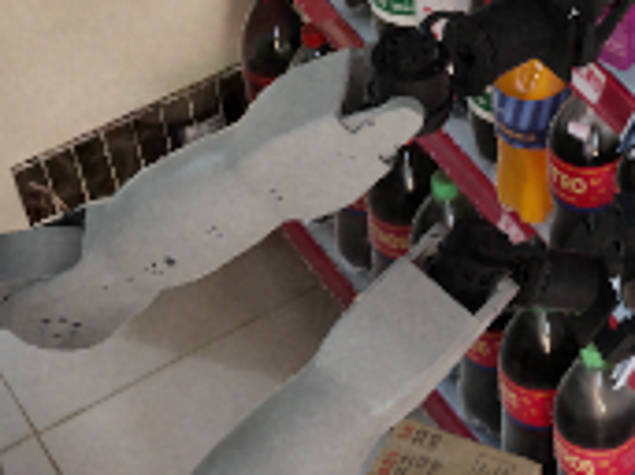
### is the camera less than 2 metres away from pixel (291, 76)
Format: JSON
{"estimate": true}

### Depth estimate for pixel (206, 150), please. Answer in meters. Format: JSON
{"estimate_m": 1.39}

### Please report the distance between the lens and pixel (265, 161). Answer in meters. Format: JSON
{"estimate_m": 1.33}

